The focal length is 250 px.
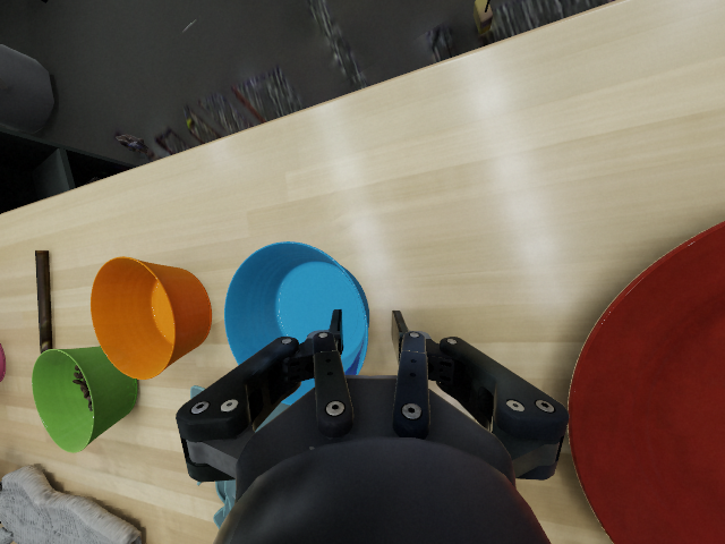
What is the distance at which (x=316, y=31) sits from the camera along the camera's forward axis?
1213 millimetres

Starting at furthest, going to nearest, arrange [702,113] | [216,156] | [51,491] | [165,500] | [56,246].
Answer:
[51,491] > [56,246] > [165,500] > [216,156] > [702,113]

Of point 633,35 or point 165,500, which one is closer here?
point 633,35

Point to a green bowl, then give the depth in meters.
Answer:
[50, 391], 0.312 meters

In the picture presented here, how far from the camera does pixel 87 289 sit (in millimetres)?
336

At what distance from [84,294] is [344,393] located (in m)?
0.446

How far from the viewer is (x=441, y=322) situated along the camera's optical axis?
19.5cm

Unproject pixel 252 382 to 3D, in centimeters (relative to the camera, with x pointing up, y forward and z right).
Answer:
(-4.6, 10.5, -4.6)

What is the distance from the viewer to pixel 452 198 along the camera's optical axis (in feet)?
0.611

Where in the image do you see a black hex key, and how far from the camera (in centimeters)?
(40, 256), 34.9 centimeters

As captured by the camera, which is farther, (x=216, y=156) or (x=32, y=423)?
(x=32, y=423)

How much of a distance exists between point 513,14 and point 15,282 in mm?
1595

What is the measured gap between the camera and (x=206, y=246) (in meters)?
0.265

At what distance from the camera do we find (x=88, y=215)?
32.4 centimetres

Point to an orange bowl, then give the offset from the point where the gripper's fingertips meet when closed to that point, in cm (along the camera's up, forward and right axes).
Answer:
(145, 298), offset (0.7, 10.3, -25.1)

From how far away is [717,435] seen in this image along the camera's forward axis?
0.144m

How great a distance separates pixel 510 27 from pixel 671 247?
50.33 inches

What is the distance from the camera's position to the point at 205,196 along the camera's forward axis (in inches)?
10.25

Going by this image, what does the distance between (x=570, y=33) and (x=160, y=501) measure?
0.610 metres

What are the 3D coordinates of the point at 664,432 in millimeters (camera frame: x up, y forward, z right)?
(-96, 151, 182)
